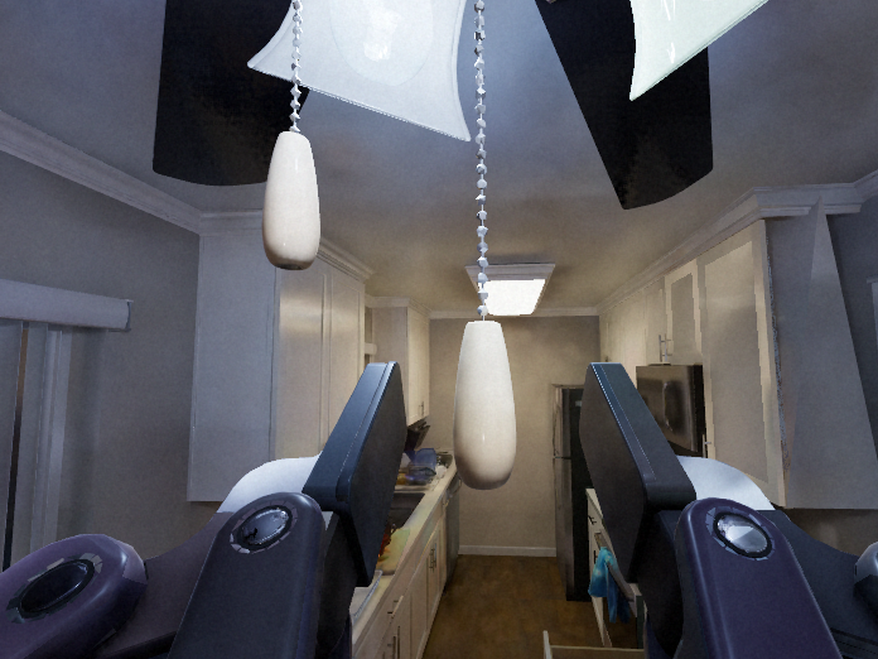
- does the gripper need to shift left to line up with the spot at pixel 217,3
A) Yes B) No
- A)
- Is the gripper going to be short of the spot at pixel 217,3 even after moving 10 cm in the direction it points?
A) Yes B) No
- A)
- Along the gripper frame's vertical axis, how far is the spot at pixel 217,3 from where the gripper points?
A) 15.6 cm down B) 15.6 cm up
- B)
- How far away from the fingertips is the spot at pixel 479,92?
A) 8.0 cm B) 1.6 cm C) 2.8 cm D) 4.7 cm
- A)
